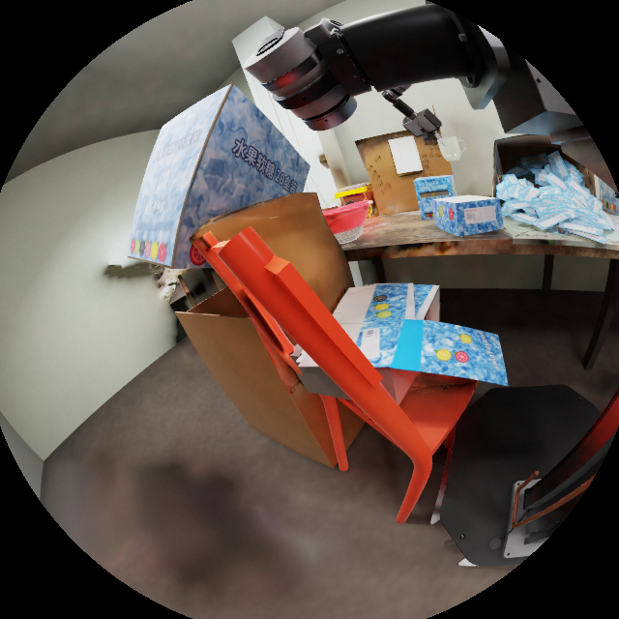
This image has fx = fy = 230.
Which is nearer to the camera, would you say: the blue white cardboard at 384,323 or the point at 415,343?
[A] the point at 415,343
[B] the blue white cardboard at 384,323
A
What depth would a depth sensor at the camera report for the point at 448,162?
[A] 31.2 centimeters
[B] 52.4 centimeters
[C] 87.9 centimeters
C
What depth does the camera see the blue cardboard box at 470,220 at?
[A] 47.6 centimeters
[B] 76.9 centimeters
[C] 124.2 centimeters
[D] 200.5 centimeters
A
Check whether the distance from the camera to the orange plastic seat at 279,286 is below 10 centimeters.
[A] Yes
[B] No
B
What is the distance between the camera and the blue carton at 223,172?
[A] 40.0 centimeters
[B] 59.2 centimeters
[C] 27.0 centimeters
A
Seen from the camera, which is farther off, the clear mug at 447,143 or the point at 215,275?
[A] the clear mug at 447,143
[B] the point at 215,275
B
